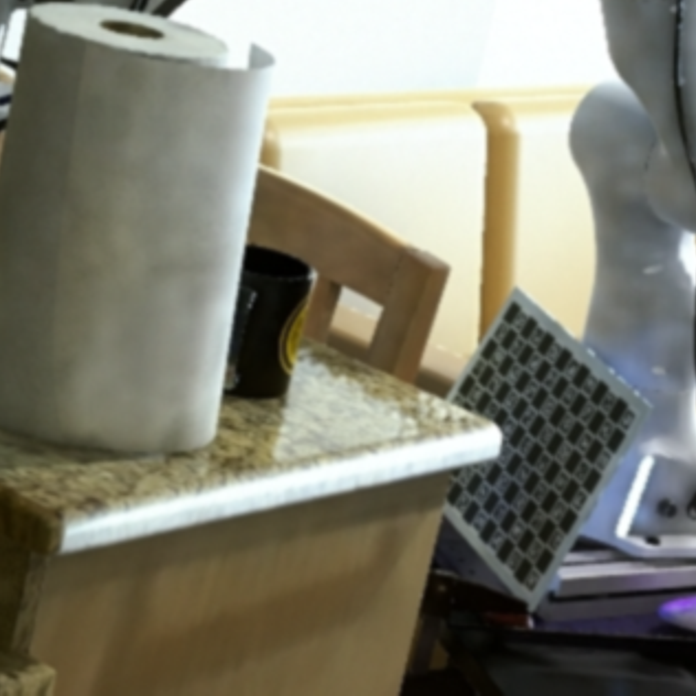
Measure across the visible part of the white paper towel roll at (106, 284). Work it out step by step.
Actual size ≈ 30.1 cm
Endpoints: (80, 446), (152, 15)
Size in the image = √((152 - 80)² + (446 - 15)²) = 437 px
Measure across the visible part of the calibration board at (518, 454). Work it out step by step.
Actual size ≈ 20.3 cm
Endpoints: (468, 541), (584, 345)
Size in the image = √((584 - 468)² + (541 - 345)²) = 228 px
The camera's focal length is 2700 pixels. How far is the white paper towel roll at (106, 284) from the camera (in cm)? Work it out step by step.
Depth = focal length × actual size / size in the image = 2700 × 30.1 / 437 = 186.0 cm
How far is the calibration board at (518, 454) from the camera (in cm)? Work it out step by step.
Depth = focal length × actual size / size in the image = 2700 × 20.3 / 228 = 240.4 cm
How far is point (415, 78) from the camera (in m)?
3.963
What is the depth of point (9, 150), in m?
1.833
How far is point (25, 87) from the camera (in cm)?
181.7
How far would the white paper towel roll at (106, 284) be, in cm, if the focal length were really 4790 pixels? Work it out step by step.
Depth = focal length × actual size / size in the image = 4790 × 30.1 / 437 = 329.9 cm
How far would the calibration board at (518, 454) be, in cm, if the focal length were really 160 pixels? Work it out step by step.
Depth = focal length × actual size / size in the image = 160 × 20.3 / 228 = 14.2 cm
